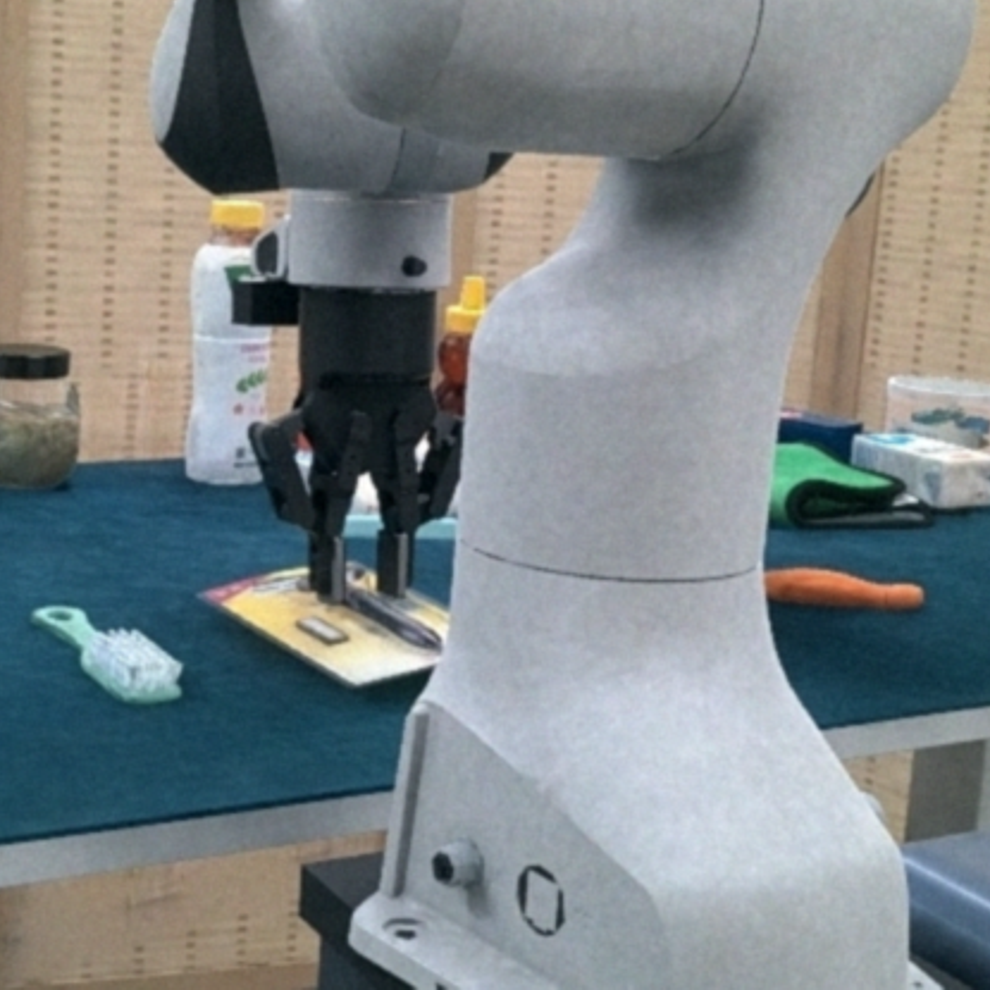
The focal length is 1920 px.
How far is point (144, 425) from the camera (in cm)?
213.6
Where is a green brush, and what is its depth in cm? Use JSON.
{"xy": [153, 673], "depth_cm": 95.7}
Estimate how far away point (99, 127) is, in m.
2.068
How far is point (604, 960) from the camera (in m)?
0.607
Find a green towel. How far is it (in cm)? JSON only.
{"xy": [814, 487], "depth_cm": 144.2}
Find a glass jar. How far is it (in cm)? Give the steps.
Position in the image: (27, 454)
Opposite edges: (28, 382), (28, 488)
Size in pixels = 488 − 382 = 106 px
Real size ≈ 7.8 cm
Depth = focal length × real size / size in pixels = 1920 × 7.8 / 106 = 141.3 cm
